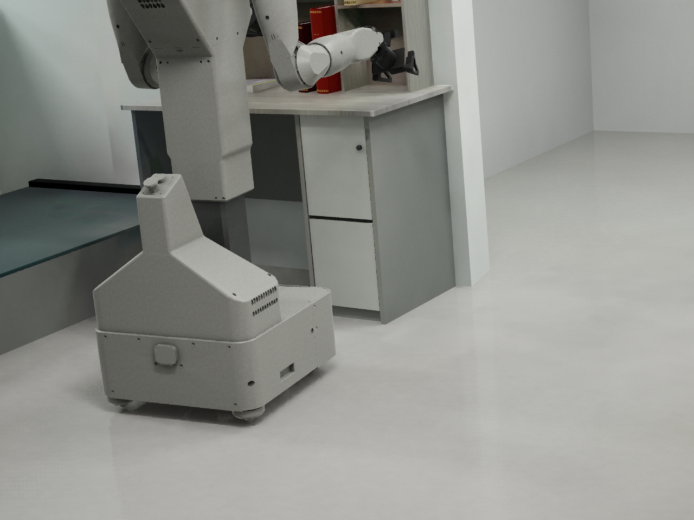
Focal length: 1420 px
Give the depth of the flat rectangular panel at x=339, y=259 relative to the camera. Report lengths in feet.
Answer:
About 14.6 ft.
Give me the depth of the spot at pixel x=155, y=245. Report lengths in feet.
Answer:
About 12.0 ft.
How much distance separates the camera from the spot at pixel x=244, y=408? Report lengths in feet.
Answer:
About 12.0 ft.
